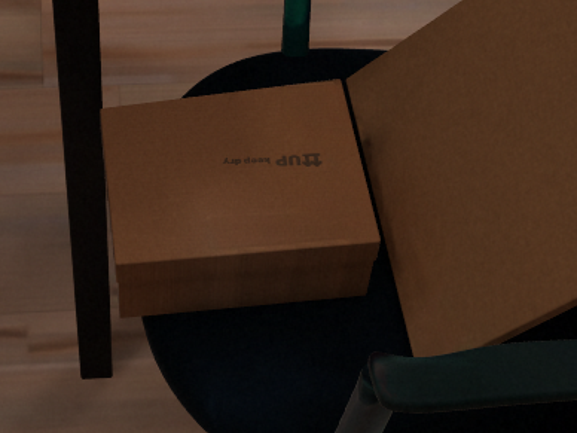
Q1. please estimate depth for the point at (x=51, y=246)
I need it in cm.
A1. 179.0 centimetres

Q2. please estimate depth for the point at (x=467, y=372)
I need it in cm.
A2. 98.5 centimetres

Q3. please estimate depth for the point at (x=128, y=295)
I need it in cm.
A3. 114.8 centimetres

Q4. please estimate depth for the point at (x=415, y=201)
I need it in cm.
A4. 123.2 centimetres

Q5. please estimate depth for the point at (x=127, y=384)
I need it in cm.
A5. 167.2 centimetres

